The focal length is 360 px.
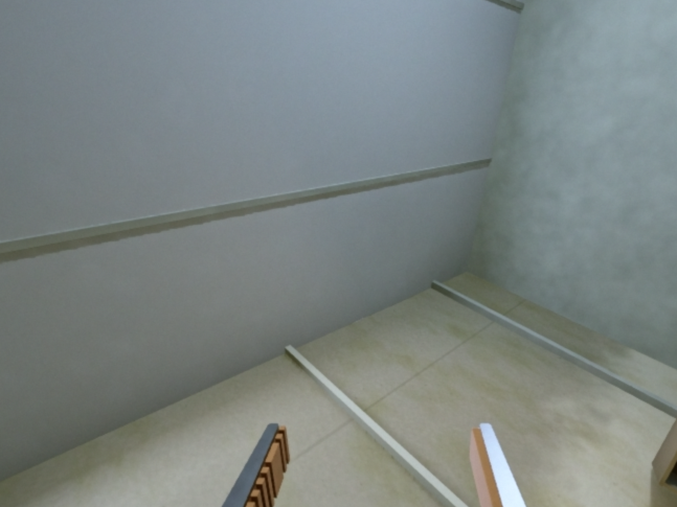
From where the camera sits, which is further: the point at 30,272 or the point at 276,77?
the point at 276,77

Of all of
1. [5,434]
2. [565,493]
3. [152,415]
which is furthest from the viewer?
[152,415]

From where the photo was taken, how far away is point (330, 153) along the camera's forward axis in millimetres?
1820

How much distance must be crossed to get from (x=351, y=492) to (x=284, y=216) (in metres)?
1.231

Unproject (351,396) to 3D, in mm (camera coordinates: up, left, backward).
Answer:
(-753, -101, -1817)

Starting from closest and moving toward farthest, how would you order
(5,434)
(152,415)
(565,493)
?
(565,493)
(5,434)
(152,415)

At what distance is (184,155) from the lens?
1.452 meters

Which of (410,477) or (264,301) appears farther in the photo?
(264,301)

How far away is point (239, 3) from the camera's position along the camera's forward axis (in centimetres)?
138.0

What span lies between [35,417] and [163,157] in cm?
105.0

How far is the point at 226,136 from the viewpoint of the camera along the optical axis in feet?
4.962

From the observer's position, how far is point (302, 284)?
202.2 centimetres

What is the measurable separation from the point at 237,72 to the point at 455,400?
1.787 meters

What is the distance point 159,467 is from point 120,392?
0.351 metres

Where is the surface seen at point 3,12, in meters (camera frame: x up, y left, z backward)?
(0.589, 0.796, -1.101)

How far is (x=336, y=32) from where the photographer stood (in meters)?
1.621

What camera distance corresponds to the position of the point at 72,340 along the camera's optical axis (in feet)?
4.782

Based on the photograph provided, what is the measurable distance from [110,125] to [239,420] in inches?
49.68

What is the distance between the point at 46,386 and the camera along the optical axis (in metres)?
1.462

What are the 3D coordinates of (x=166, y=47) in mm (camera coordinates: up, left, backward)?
(648, 510, -1310)

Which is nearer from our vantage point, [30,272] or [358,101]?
[30,272]

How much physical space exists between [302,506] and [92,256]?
1.167 meters

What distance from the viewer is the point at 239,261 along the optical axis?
1.739 meters
